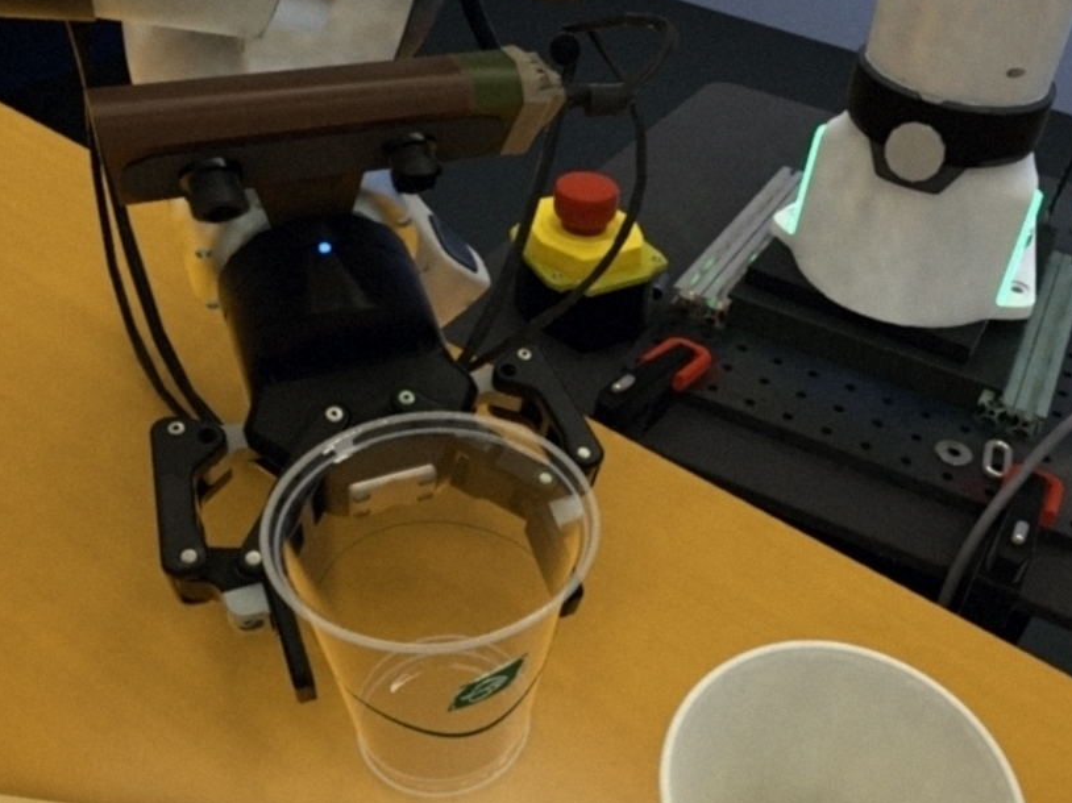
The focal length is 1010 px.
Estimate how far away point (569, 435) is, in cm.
37.5
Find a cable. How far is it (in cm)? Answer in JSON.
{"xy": [1033, 457], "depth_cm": 57.1}
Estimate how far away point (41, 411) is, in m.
0.457
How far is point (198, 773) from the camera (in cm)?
33.8
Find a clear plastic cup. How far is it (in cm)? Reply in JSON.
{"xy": [395, 560], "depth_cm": 34.8}
